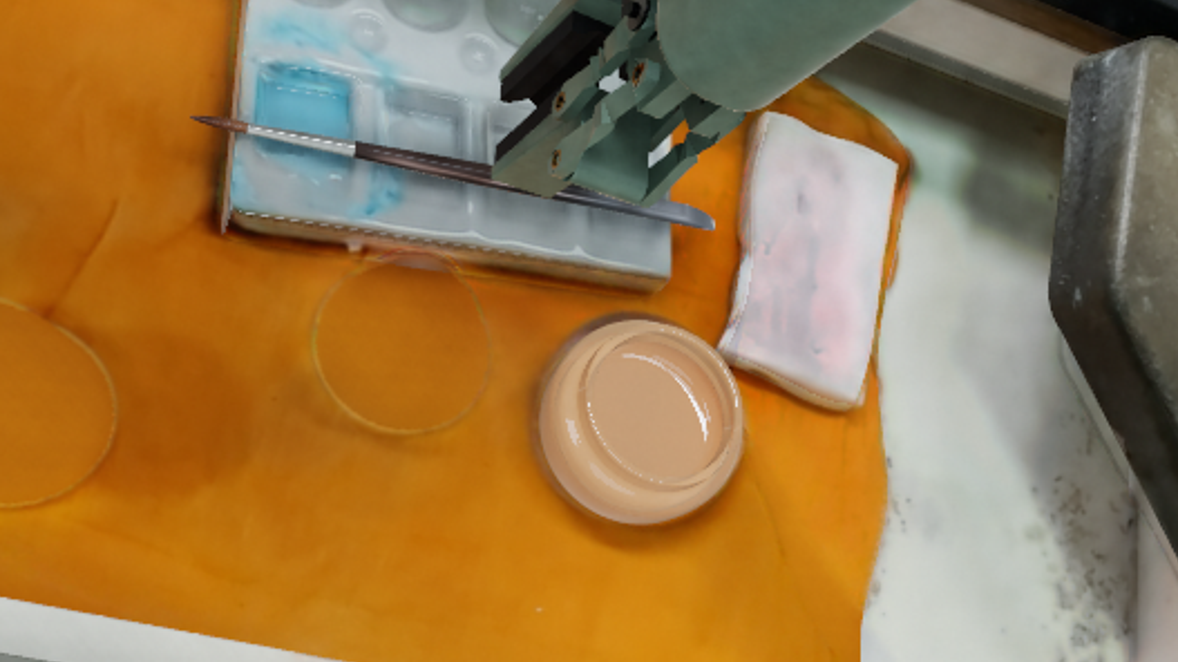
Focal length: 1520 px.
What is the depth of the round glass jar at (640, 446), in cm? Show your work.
Physical size ≈ 7.4 cm
Edges: (640, 319), (640, 523)
Size in the image = 523 - 319 = 204 px
Depth = focal length × physical size / size in the image = 1520 × 7.4 / 204 = 55.1 cm
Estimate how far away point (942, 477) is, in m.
0.648
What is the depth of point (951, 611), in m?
0.630
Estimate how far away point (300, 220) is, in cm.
52.9
